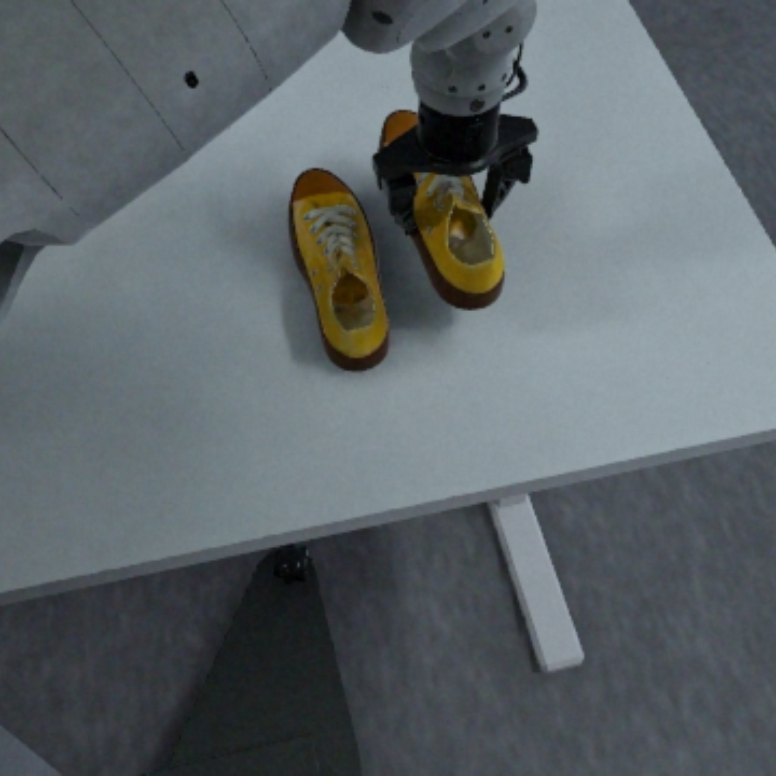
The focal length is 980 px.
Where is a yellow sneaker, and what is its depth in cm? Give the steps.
Position in the image: (324, 257)
Opposite edges: (304, 277), (379, 259)
Size in the image = sqrt((379 - 304)^2 + (277 - 259)^2) = 77 px
Physical size: about 7.6 cm
Depth = focal length * physical size / size in the image = 980 * 7.6 / 77 = 96.7 cm
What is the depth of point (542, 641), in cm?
152.7
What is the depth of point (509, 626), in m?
1.571
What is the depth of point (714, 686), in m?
1.518
